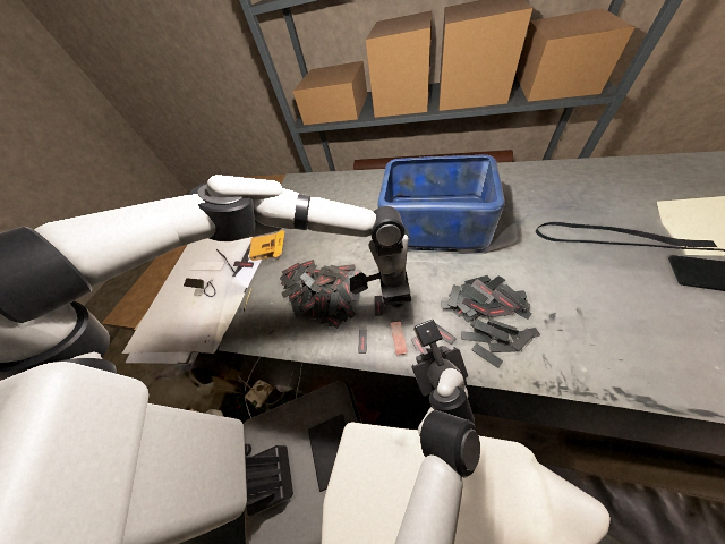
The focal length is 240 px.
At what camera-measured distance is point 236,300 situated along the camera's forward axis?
0.789 m

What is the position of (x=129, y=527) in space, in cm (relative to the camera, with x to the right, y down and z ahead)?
(-26.5, 29.1, 27.9)

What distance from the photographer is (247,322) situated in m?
0.739

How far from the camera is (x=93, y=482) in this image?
24.0 cm

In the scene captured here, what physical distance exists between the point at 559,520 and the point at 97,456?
752mm

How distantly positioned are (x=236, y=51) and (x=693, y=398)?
97.39 inches

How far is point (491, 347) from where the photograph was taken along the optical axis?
0.578 meters

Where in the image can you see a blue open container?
(471, 185)

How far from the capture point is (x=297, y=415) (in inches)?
39.79

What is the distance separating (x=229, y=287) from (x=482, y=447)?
0.835 meters

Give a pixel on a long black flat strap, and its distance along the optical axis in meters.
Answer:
(688, 245), 0.646 meters

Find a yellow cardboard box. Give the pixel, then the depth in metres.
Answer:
(264, 244), 0.888 metres

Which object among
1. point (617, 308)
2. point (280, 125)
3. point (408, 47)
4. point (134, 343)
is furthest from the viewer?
point (280, 125)

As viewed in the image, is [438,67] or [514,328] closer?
[514,328]

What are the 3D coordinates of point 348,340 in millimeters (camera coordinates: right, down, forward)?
(-38, 182, 651)

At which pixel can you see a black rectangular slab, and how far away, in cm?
[696,270], 59.4 cm

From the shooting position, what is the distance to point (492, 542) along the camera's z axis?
47.5 centimetres

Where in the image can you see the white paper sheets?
(190, 330)

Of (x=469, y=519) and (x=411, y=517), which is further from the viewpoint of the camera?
(x=469, y=519)

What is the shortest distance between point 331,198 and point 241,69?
1.415 meters

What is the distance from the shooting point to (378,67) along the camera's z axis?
117.3 centimetres

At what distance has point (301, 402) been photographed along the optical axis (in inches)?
40.80
